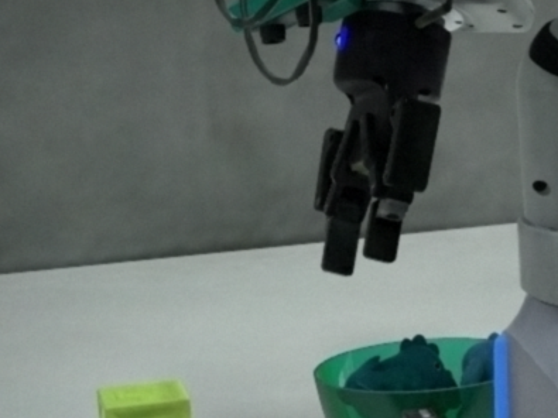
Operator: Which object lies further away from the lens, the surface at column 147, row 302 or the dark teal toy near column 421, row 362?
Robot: surface at column 147, row 302
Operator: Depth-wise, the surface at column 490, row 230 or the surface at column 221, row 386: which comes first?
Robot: surface at column 221, row 386
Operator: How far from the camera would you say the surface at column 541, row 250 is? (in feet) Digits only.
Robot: 5.0
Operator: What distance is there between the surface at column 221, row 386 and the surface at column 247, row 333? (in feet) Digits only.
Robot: 0.6
